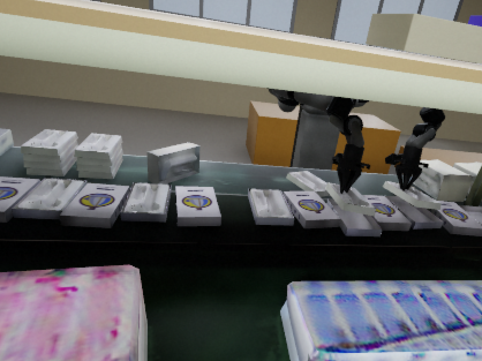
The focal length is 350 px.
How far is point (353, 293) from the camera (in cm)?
65.2
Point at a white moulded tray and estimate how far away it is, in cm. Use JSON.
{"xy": [353, 197], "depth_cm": 106.0}
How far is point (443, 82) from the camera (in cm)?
33.6
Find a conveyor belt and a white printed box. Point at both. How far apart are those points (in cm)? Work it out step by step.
Conveyor belt: pixel (238, 231), depth: about 92.6 cm
White printed box: pixel (198, 203), depth: about 96.9 cm
Difference in the image plane: about 13.6 cm
Depth difference = 96.9 - 92.6 = 4.3 cm
Total distance = sqrt(difference in the image plane^2 + depth difference^2) = sqrt(13.6^2 + 4.3^2) = 14.3 cm
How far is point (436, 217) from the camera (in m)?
1.137
